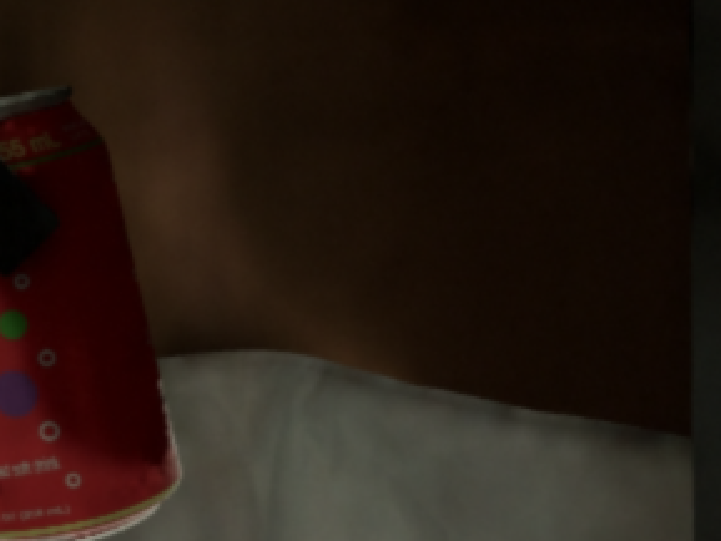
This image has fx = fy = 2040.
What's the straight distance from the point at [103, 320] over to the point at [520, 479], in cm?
21 centimeters
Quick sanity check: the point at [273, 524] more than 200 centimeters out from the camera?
No
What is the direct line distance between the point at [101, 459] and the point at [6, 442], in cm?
3 centimeters
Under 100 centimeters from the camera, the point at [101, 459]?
Yes
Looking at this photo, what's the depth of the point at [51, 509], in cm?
55 centimeters
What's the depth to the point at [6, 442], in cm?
55 centimeters
